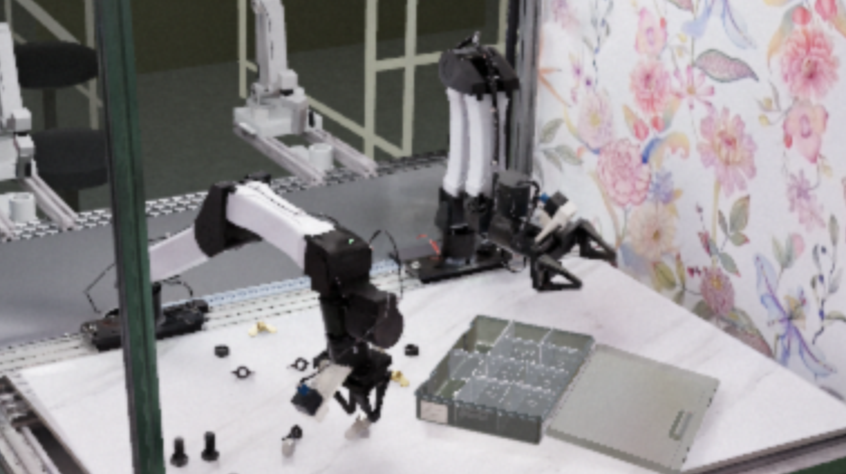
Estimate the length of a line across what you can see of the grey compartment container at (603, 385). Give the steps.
Physical span ~ 40.2 cm
Edge pixels: (439, 363), (702, 422)
Apparent span = sqrt((702 - 439)**2 + (422 - 363)**2) = 270 px
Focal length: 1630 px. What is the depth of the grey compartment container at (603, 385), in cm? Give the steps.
Depth = focal length * physical span / apparent span = 1630 * 40.2 / 270 = 242.7 cm
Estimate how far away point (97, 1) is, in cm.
164.0
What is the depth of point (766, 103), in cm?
260.5
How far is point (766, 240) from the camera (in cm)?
265.9
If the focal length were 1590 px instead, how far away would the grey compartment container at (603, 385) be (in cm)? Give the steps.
Depth = focal length * physical span / apparent span = 1590 * 40.2 / 270 = 236.7 cm
